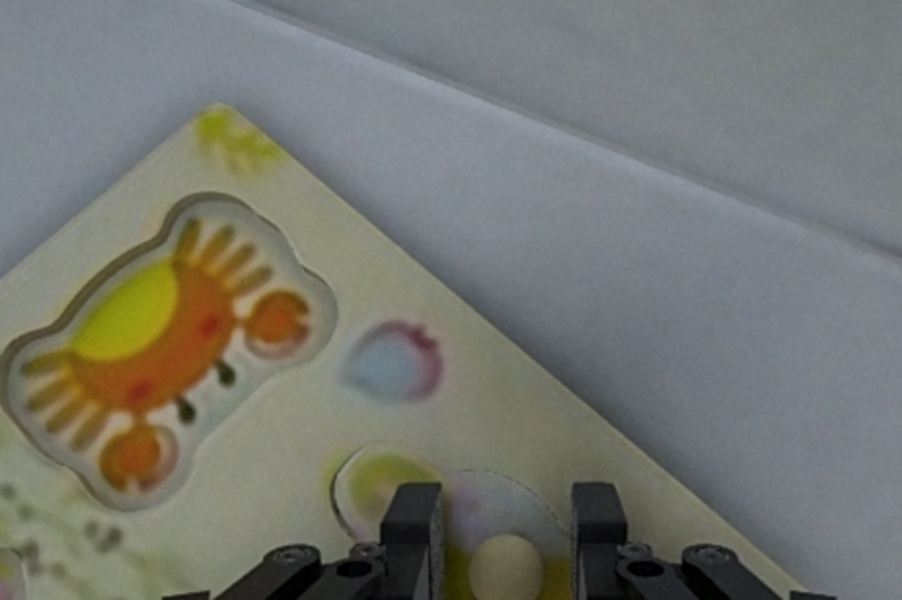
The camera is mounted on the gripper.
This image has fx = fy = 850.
> gap between jaw tips and the point at <680, 412>?
0.045 metres
> the move, not forward, that aims the claw at the point at <338, 437>?
left: 0.031 metres; up: 0.012 metres
> How far forward along the approach axis does the point at <338, 437> sit relative to the gripper's fingertips?
0.016 metres
> Gripper pointing at the point at <199, 343> with under 0.04 metres of offset from its axis? Yes or no?
no
> Find the distance between the point at <199, 343> and the camera.
0.166 metres
